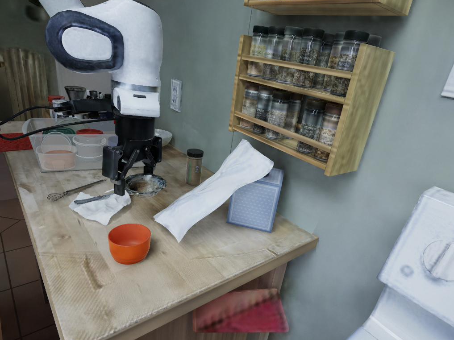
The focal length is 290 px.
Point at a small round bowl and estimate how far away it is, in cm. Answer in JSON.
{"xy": [136, 185], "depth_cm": 63.3}
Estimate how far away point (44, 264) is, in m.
0.503
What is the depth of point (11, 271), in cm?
162.0
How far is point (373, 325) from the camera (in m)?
0.479
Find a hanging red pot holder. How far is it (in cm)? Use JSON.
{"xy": [260, 313], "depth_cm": 73.1}
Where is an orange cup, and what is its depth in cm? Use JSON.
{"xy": [126, 250], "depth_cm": 51.0}
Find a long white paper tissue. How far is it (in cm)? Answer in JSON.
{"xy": [240, 172], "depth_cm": 63.4}
